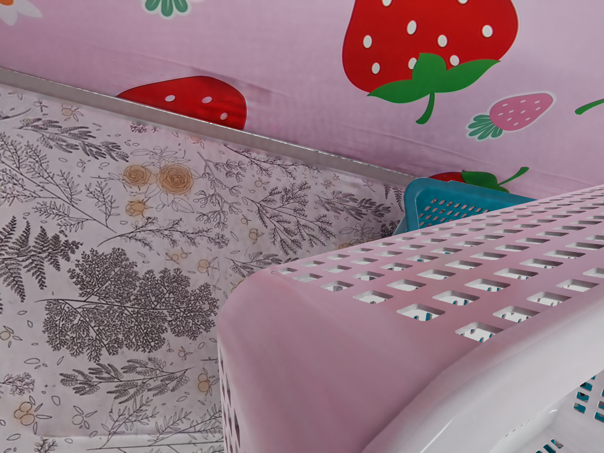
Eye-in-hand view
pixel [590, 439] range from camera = 320 millimetres.
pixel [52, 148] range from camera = 425 millimetres.
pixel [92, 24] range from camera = 410 millimetres.
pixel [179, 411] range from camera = 373 millimetres.
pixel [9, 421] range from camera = 325 millimetres.
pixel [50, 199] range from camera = 404 millimetres.
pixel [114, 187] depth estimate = 433 millimetres.
